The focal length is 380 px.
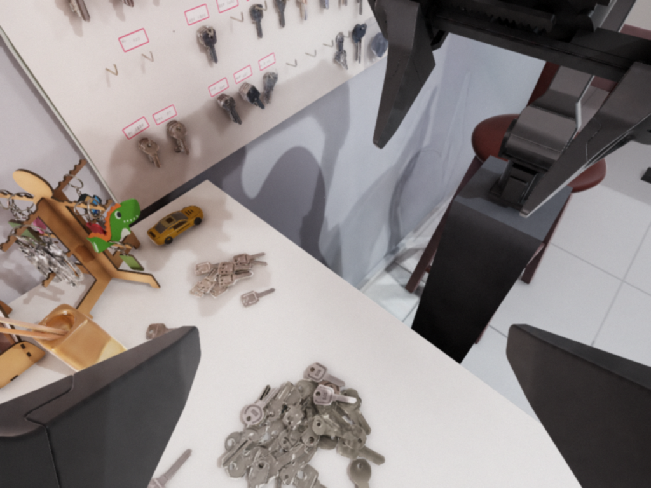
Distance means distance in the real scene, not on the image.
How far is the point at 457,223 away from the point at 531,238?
0.114 metres

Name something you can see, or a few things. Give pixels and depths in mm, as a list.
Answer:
- key (240, 467): 369 mm
- silver keychains (54, 257): 405 mm
- wooden keychain stand (53, 208): 400 mm

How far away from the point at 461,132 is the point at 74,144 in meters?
1.401

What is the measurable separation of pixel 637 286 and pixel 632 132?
5.510 ft

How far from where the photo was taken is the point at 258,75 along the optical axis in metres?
0.616

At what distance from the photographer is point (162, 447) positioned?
0.278 ft

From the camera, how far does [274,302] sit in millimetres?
487

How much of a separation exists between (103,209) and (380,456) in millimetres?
375

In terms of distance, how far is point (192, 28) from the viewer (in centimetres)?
49.7

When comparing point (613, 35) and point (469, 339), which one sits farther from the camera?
point (469, 339)

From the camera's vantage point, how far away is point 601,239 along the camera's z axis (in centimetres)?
162.2

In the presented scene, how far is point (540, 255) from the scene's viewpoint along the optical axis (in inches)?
52.12

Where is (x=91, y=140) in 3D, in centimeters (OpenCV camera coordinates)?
(-29.7, -13.2, 47.5)

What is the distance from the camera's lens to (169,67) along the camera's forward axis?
0.501 m

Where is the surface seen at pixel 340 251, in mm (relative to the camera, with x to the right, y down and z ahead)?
(49, 24, 1236)

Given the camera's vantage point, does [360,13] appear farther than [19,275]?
Yes

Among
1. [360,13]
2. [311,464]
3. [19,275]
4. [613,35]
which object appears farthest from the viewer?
[360,13]

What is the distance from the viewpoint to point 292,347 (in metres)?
0.449
